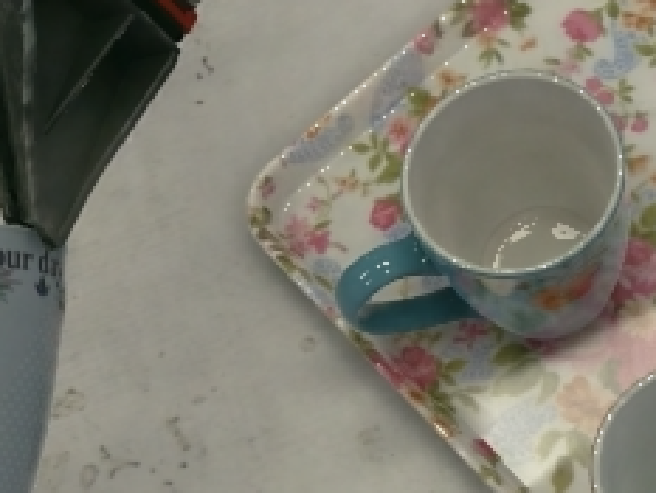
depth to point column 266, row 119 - 5 ft
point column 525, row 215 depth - 5 ft
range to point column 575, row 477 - 5 ft
